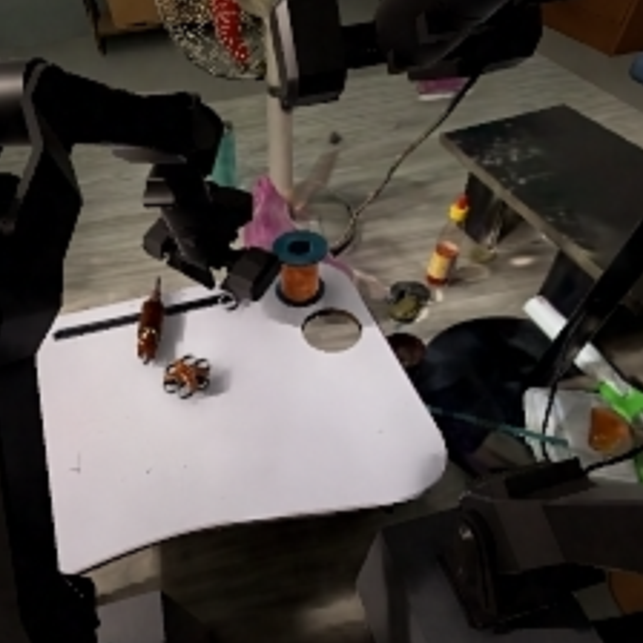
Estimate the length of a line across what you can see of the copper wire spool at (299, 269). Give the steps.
True size: about 10.6 cm
Endpoints: (299, 229), (299, 307)
Size in the image = 307 - 229 = 78 px
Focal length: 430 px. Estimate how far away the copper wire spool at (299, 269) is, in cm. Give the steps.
Distance = focal length * true size / size in the image = 430 * 10.6 / 78 = 58.4 cm
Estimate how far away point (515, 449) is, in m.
0.691
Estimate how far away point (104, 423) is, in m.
0.527
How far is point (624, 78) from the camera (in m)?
1.544
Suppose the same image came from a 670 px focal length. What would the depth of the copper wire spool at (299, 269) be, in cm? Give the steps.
Distance = focal length * true size / size in the image = 670 * 10.6 / 78 = 91.1 cm
